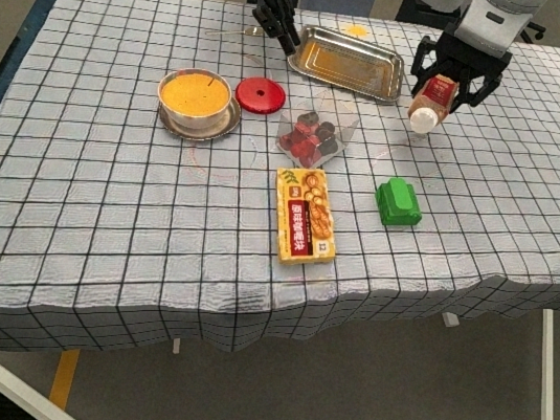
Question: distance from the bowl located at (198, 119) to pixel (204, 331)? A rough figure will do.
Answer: 33 cm

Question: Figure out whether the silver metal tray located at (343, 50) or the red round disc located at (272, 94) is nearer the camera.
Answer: The red round disc

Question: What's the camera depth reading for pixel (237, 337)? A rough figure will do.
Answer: 54 cm

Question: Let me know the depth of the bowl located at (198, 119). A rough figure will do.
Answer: 56 cm

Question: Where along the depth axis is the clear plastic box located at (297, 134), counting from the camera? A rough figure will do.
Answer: 55 cm

